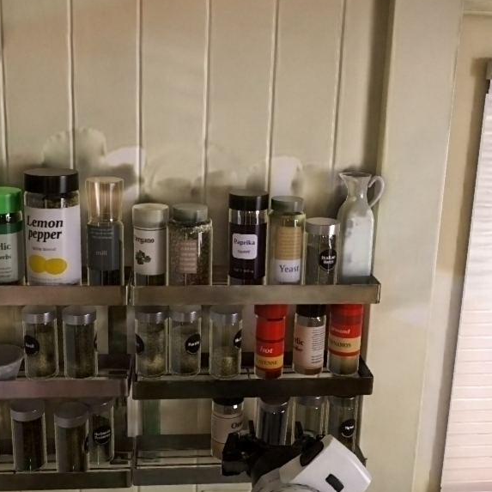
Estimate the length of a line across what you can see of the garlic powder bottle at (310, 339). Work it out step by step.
Physical size ≈ 4.1 cm
Endpoints: (293, 338), (324, 340)
Size in the image = √((324 − 293)² + (340 − 338)²) = 31 px
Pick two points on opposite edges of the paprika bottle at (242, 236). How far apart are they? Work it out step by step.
Physical size ≈ 4.7 cm
Endpoints: (228, 236), (266, 237)
Size in the image = √((266 − 228)² + (237 − 236)²) = 38 px
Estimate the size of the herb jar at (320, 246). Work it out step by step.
Physical size ≈ 8.5 cm
Endpoints: (319, 284), (322, 217)
Size in the image = √((322 − 319)² + (284 − 217)²) = 67 px
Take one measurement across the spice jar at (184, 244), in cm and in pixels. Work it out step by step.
Physical size ≈ 5.5 cm
Endpoints: (166, 244), (211, 244)
Size in the image = 211 − 166 = 45 px
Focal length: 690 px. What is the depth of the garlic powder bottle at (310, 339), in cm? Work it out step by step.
Depth = focal length × physical size ÷ size in the image = 690 × 4.1 ÷ 31 = 91.3 cm
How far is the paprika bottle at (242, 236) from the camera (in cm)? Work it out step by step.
Depth = focal length × physical size ÷ size in the image = 690 × 4.7 ÷ 38 = 85.3 cm
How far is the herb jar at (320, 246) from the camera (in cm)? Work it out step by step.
Depth = focal length × physical size ÷ size in the image = 690 × 8.5 ÷ 67 = 87.5 cm
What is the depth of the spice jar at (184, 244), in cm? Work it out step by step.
Depth = focal length × physical size ÷ size in the image = 690 × 5.5 ÷ 45 = 84.3 cm
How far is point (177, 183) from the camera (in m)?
0.887
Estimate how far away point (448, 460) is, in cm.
113.5
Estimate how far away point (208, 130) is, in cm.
87.5
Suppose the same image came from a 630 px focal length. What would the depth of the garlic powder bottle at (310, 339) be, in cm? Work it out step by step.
Depth = focal length × physical size ÷ size in the image = 630 × 4.1 ÷ 31 = 83.3 cm
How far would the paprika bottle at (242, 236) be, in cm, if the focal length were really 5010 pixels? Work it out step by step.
Depth = focal length × physical size ÷ size in the image = 5010 × 4.7 ÷ 38 = 619.7 cm
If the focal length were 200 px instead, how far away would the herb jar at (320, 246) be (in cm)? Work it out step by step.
Depth = focal length × physical size ÷ size in the image = 200 × 8.5 ÷ 67 = 25.4 cm
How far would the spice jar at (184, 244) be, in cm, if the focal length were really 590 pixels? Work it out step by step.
Depth = focal length × physical size ÷ size in the image = 590 × 5.5 ÷ 45 = 72.1 cm
